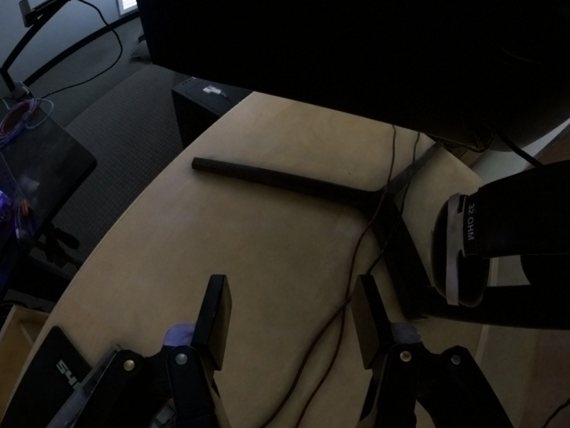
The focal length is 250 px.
[INFO] range to the surface at 123,234: 28 centimeters
[INFO] the keyboard cable located at 287,396/the surface at 401,367 farther from lens: the keyboard cable located at 287,396
[INFO] farthest of the surface at 379,216 and the surface at 385,334: the surface at 379,216
[INFO] the surface at 20,200 distance from lens: 27 centimeters
[INFO] the surface at 27,312 depth: 25 centimeters
